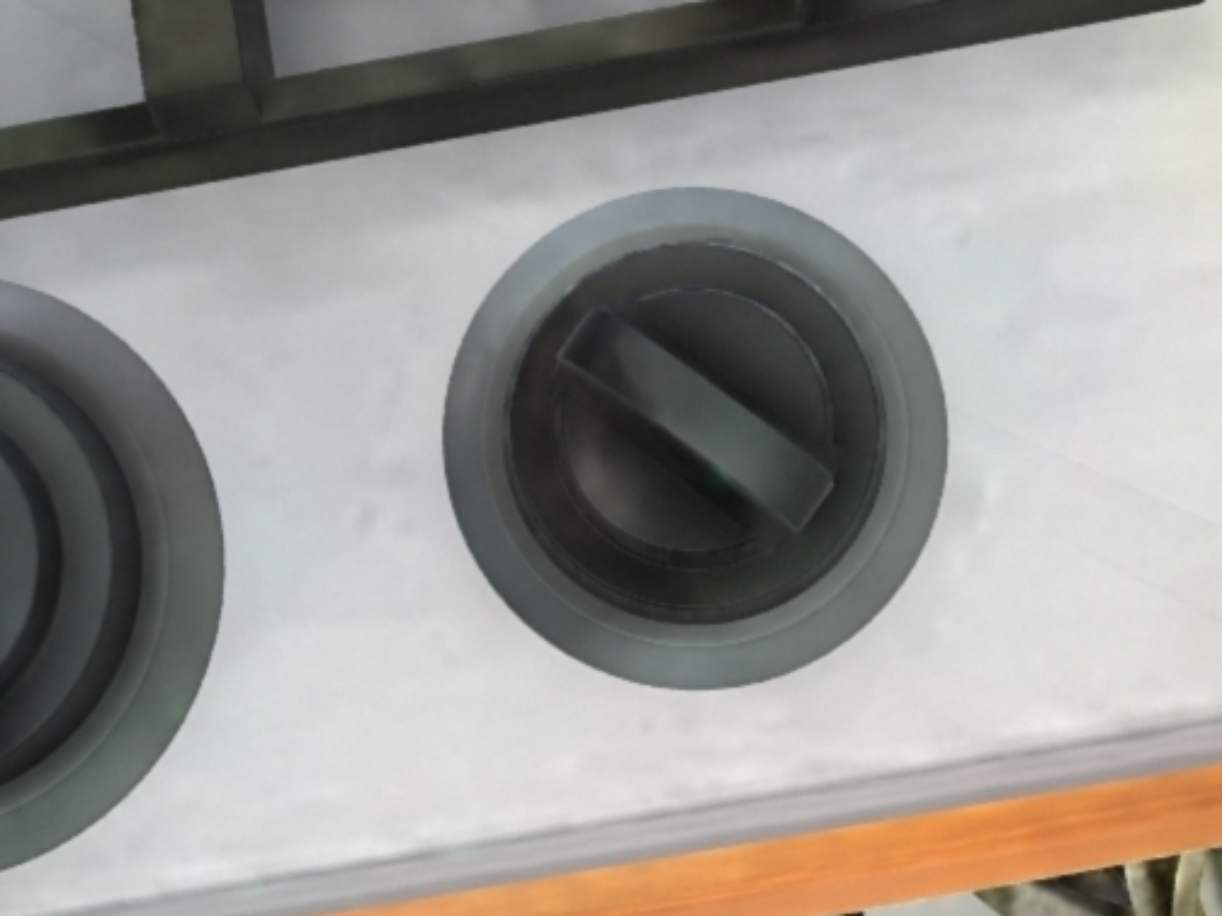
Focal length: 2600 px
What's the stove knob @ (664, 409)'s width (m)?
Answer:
0.037
